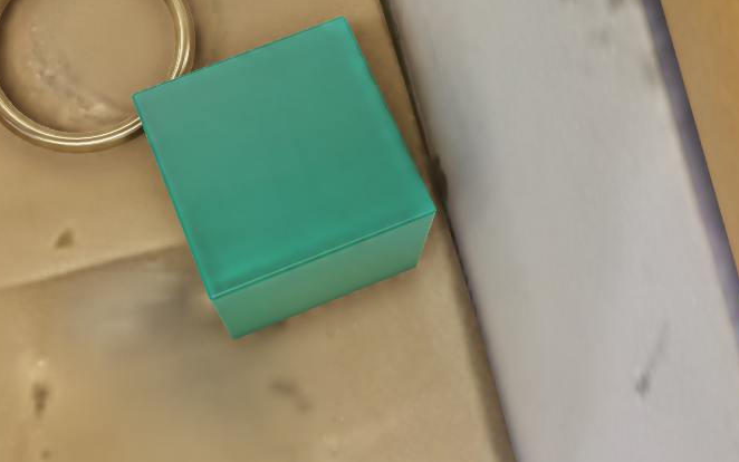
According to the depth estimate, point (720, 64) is 7.4 cm from the camera.
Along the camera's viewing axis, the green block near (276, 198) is 12.2 cm out.
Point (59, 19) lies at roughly 15.8 cm from the camera.
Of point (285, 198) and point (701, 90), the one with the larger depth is point (285, 198).
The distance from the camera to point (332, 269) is 12.9 cm.
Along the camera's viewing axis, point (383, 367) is 14.6 cm out.
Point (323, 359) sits 14.6 cm from the camera.
